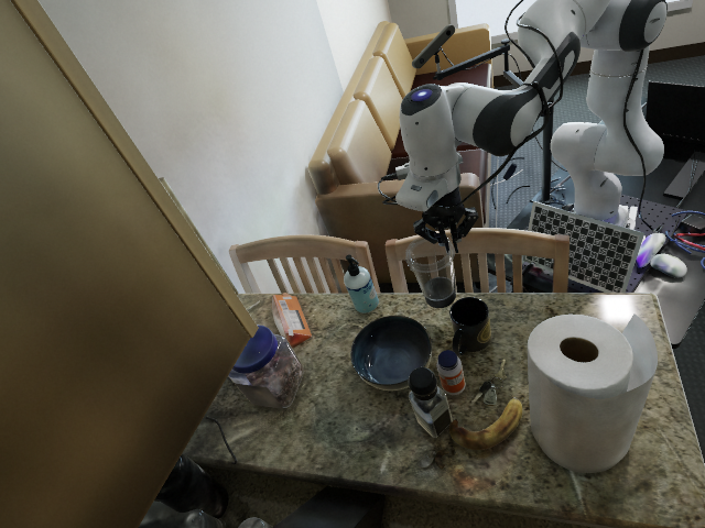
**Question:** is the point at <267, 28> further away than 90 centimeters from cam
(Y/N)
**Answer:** Y

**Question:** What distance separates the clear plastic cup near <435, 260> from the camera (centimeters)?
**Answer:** The clear plastic cup near <435, 260> sits about 105 centimeters away.

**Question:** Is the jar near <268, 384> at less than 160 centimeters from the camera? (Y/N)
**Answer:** Y

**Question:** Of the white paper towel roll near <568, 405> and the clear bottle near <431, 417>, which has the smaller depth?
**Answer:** That's the white paper towel roll.

